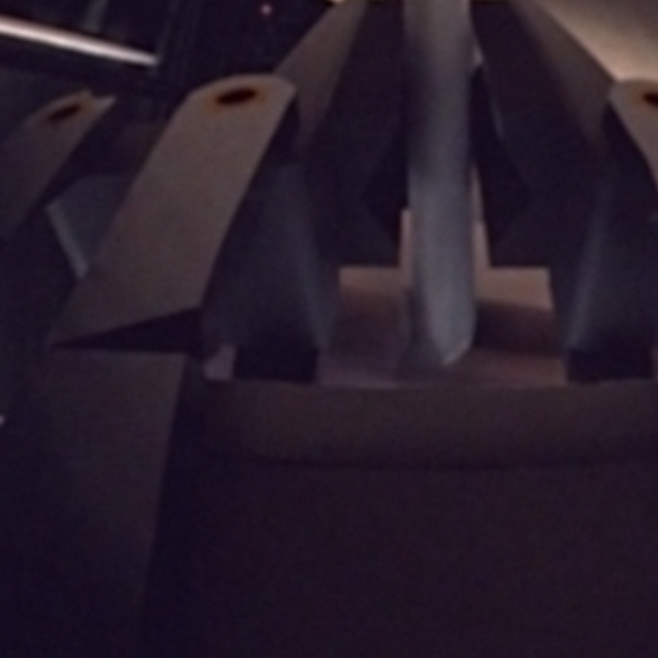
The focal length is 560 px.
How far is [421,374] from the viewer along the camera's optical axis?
0.085 metres

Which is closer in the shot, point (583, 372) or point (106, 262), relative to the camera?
point (106, 262)

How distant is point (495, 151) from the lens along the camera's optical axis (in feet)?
0.246

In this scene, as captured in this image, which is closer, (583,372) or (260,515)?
(260,515)

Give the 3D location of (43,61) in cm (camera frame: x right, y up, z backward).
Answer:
(-49.3, 41.8, -77.8)

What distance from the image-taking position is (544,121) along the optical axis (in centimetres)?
5.2

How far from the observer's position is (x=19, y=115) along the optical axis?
157.3cm

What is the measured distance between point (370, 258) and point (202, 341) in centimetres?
4.3

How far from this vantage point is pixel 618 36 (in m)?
0.218

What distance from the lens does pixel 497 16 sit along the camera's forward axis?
0.253ft

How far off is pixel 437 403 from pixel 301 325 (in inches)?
1.33

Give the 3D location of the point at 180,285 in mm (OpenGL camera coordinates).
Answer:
(-8, 2, -31)

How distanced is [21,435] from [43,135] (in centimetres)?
3.6

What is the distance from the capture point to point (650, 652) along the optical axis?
18 millimetres

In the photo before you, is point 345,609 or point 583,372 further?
point 583,372

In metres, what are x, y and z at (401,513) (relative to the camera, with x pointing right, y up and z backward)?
(0.003, -0.009, -0.025)

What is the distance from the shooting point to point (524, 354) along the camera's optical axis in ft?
0.311

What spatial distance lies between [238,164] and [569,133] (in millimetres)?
36

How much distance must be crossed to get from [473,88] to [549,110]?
0.049 meters

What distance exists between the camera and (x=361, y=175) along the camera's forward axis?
61 mm
